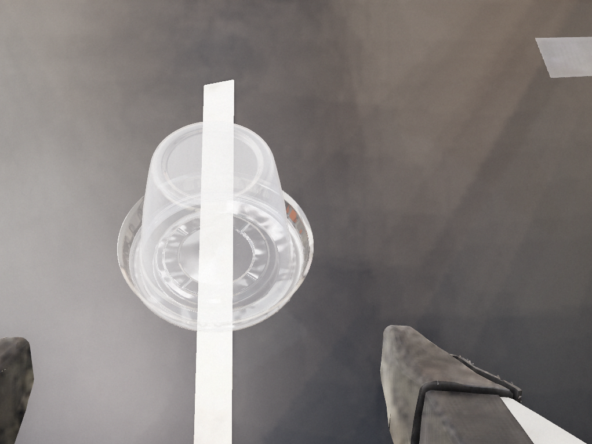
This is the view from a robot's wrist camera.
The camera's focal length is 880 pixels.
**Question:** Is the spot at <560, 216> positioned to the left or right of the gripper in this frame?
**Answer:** right

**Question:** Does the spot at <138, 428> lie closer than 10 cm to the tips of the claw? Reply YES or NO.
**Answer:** YES

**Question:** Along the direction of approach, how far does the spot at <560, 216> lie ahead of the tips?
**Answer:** 8.5 cm

